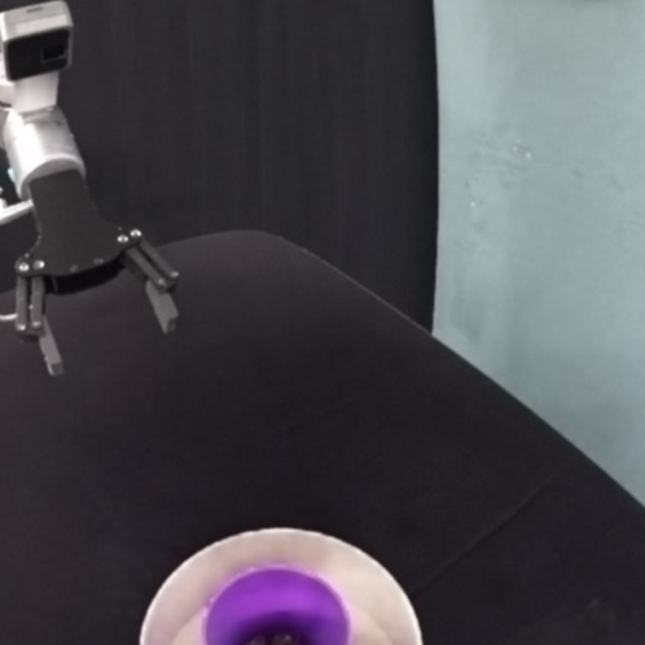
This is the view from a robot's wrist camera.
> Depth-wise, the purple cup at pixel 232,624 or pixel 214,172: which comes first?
The purple cup at pixel 232,624
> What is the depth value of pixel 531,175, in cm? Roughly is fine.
Approx. 65 centimeters
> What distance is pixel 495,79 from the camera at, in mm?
Approx. 625 millimeters
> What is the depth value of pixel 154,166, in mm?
Approx. 737 millimeters
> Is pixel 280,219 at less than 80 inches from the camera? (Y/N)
Y
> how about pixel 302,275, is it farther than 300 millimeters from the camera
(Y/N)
Y
